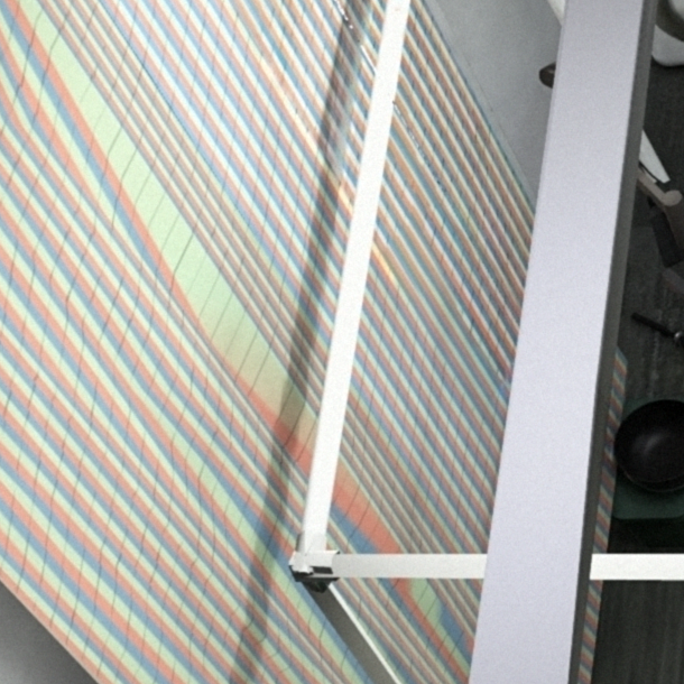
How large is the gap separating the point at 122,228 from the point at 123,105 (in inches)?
6.08

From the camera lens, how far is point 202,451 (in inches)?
143.64

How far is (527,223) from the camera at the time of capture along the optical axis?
16.339ft

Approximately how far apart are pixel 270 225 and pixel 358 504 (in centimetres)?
48.7

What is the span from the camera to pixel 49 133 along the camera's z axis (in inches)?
130.05

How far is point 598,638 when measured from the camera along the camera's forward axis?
5.338 metres

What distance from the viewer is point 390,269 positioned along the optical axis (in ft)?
14.214

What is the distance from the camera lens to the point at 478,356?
15.404 ft

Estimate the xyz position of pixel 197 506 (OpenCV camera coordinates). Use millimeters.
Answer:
(-189, 216, 3643)

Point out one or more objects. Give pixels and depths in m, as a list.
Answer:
- round black container (653,449): 5.334 m

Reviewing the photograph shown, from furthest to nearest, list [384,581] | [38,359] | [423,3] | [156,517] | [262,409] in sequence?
[423,3]
[384,581]
[262,409]
[156,517]
[38,359]

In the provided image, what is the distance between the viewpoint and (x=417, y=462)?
4.399 meters

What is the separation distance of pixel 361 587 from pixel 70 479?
0.951 meters

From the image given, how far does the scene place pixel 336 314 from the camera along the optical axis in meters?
3.632

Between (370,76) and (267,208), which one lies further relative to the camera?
(370,76)

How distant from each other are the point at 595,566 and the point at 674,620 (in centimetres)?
205.3

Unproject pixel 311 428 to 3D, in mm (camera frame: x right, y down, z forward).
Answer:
(-44, 125, 3990)

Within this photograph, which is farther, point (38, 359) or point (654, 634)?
point (654, 634)
